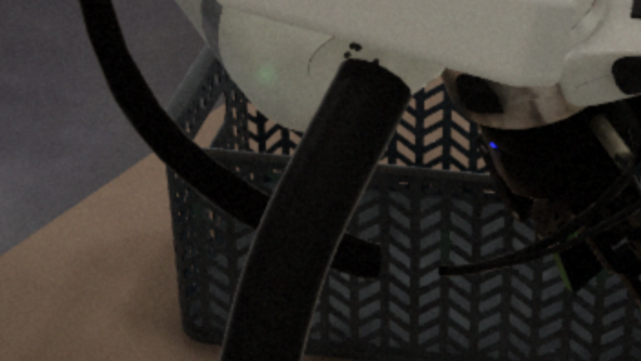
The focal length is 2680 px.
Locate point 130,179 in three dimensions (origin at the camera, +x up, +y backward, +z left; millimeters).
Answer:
(1, -1752, 124)

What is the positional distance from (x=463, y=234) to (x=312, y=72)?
1.096ft

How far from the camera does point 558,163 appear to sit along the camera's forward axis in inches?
50.49

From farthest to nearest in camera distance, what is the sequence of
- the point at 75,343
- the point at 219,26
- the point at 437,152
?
the point at 437,152, the point at 75,343, the point at 219,26

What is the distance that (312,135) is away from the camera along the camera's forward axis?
0.60 meters

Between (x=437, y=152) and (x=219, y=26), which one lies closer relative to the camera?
(x=219, y=26)

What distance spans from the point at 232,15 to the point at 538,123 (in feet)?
0.54

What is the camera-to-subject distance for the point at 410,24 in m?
0.59

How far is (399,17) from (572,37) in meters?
0.65

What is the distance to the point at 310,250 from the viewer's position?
1.921ft

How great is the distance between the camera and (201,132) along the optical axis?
5.960 feet

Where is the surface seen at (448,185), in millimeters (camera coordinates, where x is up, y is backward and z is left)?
(-2, -1472, -71)

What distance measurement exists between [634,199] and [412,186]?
0.20 metres

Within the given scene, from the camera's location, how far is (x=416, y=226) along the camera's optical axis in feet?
4.89

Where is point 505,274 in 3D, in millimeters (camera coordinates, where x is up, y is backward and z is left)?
(-52, -1491, -103)

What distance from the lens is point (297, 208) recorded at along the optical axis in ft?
1.93

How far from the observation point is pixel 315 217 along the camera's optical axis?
58.7 centimetres

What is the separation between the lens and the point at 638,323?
1.49m

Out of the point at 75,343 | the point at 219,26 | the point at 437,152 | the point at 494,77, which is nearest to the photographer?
the point at 494,77

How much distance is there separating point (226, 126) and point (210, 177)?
41.7cm

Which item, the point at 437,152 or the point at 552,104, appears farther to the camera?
the point at 437,152

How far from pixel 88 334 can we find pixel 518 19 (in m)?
1.01
